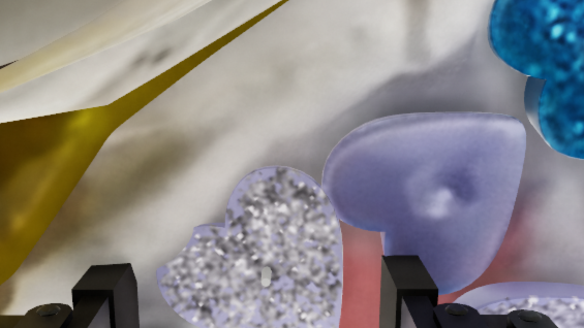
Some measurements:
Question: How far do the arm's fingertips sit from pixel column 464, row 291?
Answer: About 4.6 cm from pixel column 464, row 291.

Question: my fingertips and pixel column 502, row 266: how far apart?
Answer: The gap is 5.3 cm.

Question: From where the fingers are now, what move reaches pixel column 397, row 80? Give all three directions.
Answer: That's 2.6 cm right, 4.1 cm up and 0.6 cm forward.

